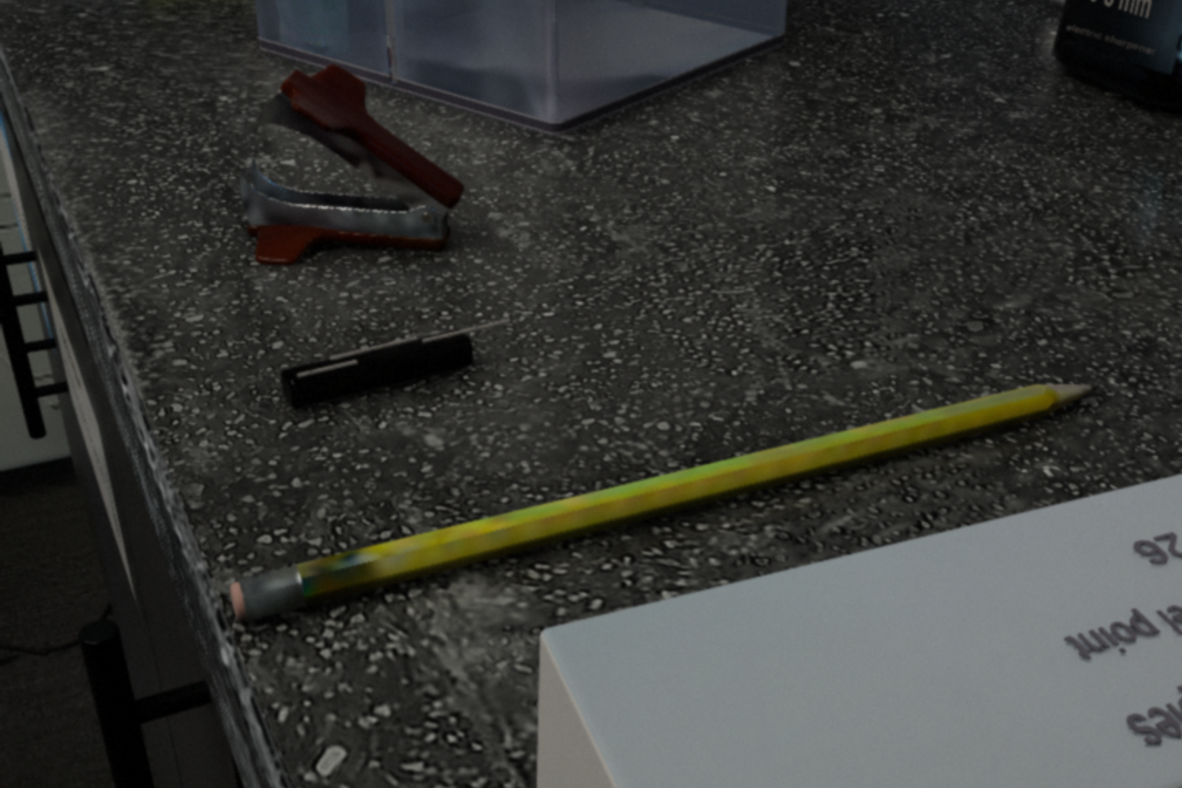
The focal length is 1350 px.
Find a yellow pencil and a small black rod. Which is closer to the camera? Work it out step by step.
Yellow pencil: at (294, 592), depth ~ 23.6 cm
Small black rod: at (380, 364), depth ~ 30.3 cm
Comparison: 23.6 < 30.3
Closer to the camera: yellow pencil
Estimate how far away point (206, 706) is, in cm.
48.3
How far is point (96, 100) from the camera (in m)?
0.46
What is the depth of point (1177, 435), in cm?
30.4
